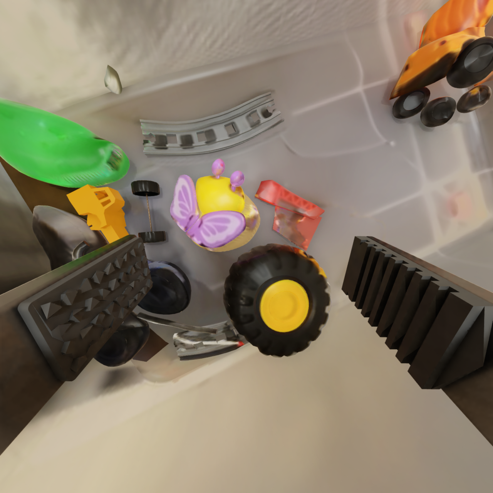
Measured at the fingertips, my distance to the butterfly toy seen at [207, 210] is 6.3cm.
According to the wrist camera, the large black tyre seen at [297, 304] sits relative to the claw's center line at 5.6cm down.
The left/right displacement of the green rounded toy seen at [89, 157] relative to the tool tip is 10.2cm left.
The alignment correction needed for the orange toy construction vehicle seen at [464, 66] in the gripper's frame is 15.3cm right and 10.3cm up.
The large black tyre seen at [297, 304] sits 13.1cm from the camera.
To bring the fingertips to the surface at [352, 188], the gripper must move 9.9cm right, 2.0cm up and 11.4cm forward.
